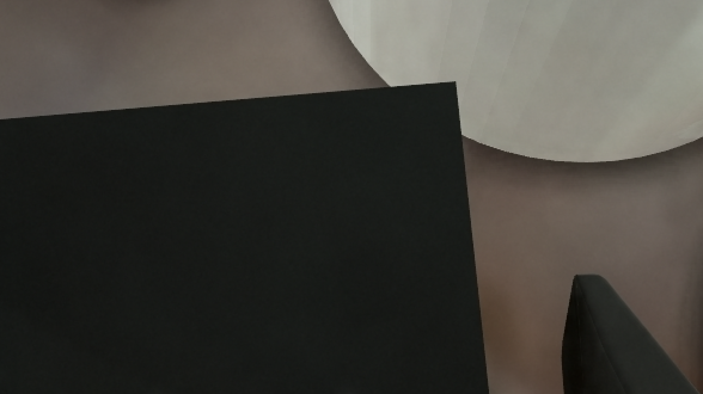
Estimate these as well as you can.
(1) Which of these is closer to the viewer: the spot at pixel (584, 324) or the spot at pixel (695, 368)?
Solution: It's the spot at pixel (584, 324).
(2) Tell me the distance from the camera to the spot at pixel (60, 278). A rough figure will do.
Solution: I'd say 11 cm.
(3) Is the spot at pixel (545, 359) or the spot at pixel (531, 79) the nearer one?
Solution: Closer: the spot at pixel (531, 79)
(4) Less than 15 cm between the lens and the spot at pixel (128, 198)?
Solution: yes
